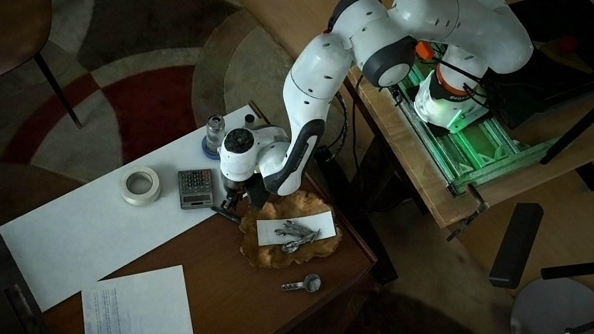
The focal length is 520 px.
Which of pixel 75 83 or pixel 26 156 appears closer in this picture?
pixel 26 156

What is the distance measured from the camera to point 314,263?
158.9 centimetres

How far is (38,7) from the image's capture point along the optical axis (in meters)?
1.782

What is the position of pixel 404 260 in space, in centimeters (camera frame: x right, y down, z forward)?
(42.7, 37.2, 207.0)

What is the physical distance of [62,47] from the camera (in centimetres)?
233.6

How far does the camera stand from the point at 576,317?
2.039 m

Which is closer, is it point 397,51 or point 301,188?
point 397,51

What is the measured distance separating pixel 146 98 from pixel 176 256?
0.960 meters

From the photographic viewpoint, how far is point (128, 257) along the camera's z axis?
4.972 ft

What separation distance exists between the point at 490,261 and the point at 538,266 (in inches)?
8.06

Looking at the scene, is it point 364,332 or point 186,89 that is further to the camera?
point 186,89

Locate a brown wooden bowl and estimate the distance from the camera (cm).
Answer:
[271,255], 153.3 cm

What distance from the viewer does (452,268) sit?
2083 mm

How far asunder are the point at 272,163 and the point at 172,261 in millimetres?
503

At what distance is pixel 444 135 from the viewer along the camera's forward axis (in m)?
1.474

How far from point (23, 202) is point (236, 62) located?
3.535ft

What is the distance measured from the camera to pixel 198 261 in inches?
60.72

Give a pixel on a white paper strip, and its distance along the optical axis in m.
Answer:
[326, 229], 1.615 m

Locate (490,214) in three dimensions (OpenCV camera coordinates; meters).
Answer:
(0.829, 0.205, 2.243)
